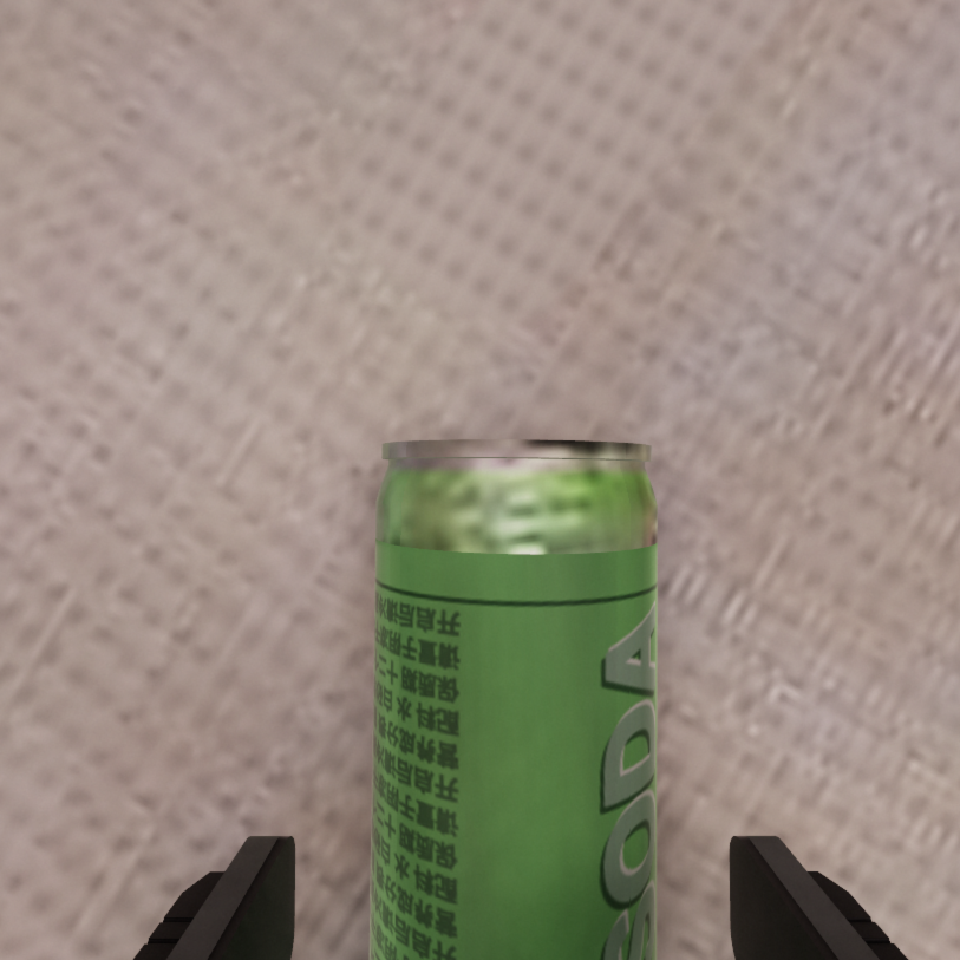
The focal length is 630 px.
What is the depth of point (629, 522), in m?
0.105
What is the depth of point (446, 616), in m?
0.100
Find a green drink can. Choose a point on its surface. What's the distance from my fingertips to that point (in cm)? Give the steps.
Where the fingertips would meet: at (511, 884), depth ≈ 10.7 cm
Green drink can: at (491, 940), depth ≈ 9.6 cm
Ahead = object depth − fingertip depth = 9.6 − 10.7 = -1.1 cm
Right of the fingertips ≈ -0.4 cm
Down from the fingertips ≈ 0.1 cm
Distance = √(ahead² + right² + down²) = √((-1.1)² + (-0.4)² + 0.1²) = 1.2 cm
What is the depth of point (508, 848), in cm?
9.7
